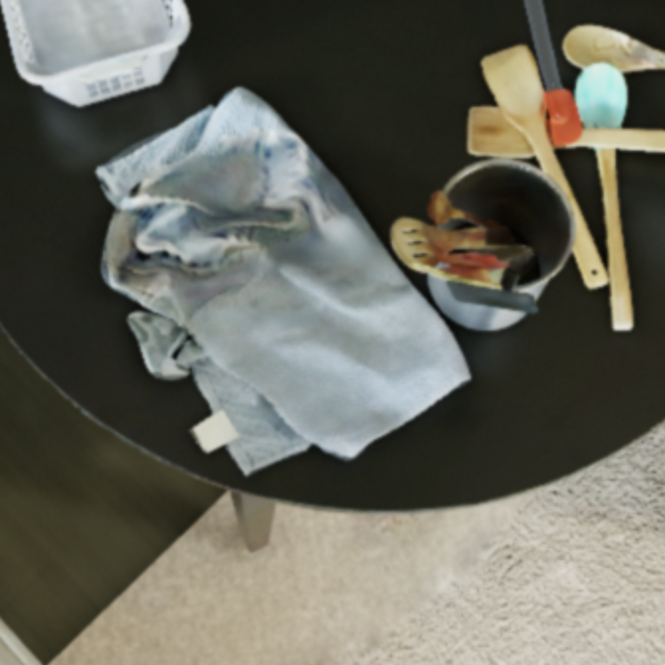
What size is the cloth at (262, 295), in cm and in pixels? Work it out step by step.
Actual size ≈ 43.8 cm
Edge pixels: (154, 134), (364, 447)
Size in the image = √((364 - 154)² + (447 - 134)²) = 377 px
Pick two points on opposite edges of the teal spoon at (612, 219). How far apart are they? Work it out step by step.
Actual size ≈ 21.3 cm
Edge pixels: (605, 148), (623, 330)
Size in the image = √((623 - 605)² + (330 - 148)²) = 183 px
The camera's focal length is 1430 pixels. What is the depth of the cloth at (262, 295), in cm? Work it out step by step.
Depth = focal length × actual size / size in the image = 1430 × 43.8 / 377 = 166.1 cm
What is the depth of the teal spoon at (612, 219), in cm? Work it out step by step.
Depth = focal length × actual size / size in the image = 1430 × 21.3 / 183 = 166.4 cm
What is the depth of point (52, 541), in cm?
226.4
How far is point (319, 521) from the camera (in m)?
2.27
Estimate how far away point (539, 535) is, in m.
2.26
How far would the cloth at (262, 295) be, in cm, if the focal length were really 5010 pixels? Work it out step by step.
Depth = focal length × actual size / size in the image = 5010 × 43.8 / 377 = 582.1 cm
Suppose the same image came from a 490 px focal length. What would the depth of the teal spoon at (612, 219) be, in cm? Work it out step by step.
Depth = focal length × actual size / size in the image = 490 × 21.3 / 183 = 57.0 cm
